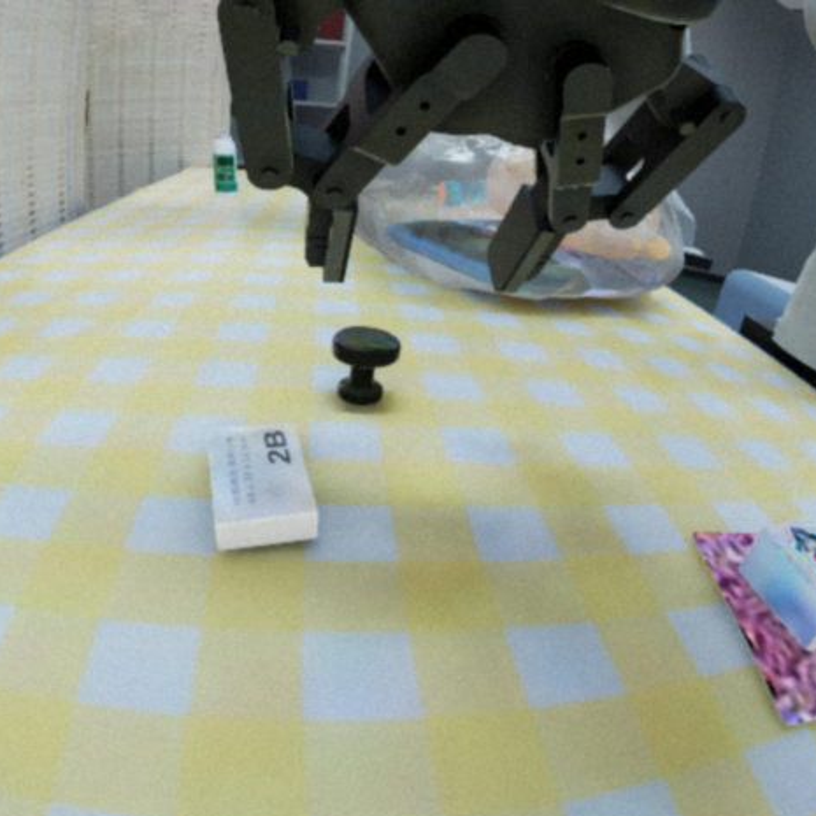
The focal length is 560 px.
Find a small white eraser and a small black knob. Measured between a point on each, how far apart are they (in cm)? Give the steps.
Small white eraser: pixel (251, 471), depth: about 17.3 cm
Small black knob: pixel (386, 351), depth: about 22.9 cm
Difference in the image plane: about 6.1 cm
Depth difference = 22.9 - 17.3 = 5.6 cm
Straight-line distance = sqrt(difference in the image plane^2 + depth difference^2) = sqrt(6.1^2 + 5.6^2) = 8.3 cm
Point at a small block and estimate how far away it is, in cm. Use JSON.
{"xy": [788, 569], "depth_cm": 14.8}
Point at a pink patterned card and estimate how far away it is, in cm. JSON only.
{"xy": [778, 657], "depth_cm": 13.8}
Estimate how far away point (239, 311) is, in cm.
32.7
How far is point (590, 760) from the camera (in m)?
0.111
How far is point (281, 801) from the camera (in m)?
0.095
